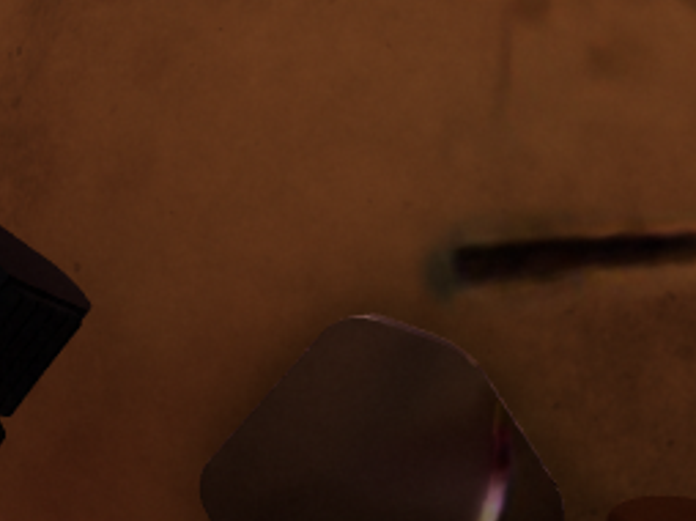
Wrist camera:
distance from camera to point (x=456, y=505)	91 mm
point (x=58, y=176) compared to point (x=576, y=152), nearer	point (x=576, y=152)
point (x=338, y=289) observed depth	116 mm
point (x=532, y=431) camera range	107 mm
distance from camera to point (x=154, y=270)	124 mm
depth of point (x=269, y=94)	122 mm
